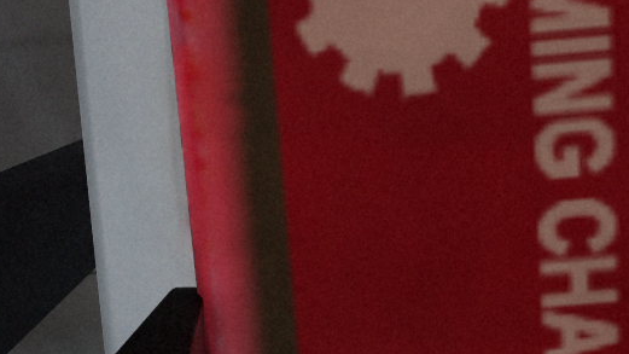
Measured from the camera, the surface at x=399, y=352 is 10 centimetres away.
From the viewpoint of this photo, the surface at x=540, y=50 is 10 centimetres away.
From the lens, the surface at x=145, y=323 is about 10 centimetres away.
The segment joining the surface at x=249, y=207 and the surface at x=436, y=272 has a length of 2 centimetres.
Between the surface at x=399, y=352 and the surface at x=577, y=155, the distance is 3 centimetres.
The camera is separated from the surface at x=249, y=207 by 10 centimetres.
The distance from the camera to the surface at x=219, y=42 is 10 centimetres.
